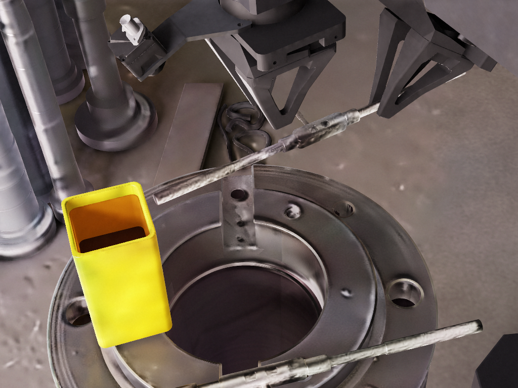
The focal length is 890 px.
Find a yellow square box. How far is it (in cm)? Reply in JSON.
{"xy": [126, 233], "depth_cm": 58.8}
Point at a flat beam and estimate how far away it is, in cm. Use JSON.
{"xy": [199, 115], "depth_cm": 218.7}
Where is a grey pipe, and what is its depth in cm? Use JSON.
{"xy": [56, 133], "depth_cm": 181.7}
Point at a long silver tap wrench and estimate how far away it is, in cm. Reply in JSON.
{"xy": [318, 364], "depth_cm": 56.9}
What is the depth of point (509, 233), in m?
1.92
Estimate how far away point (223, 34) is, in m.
0.55
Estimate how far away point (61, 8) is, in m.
2.27
